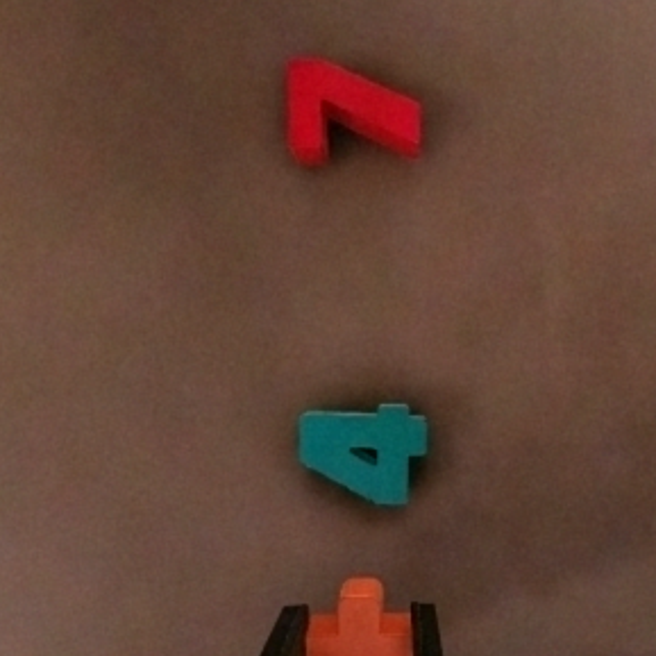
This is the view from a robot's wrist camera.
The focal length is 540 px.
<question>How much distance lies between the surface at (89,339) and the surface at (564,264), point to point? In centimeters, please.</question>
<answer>15 centimeters</answer>
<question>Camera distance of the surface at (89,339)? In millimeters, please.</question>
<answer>185 millimeters</answer>
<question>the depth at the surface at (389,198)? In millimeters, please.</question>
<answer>174 millimeters</answer>
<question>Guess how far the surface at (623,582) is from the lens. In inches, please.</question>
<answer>6 inches</answer>
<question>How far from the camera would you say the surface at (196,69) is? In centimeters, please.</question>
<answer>19 centimeters</answer>
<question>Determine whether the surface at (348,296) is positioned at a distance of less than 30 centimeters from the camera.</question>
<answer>yes</answer>
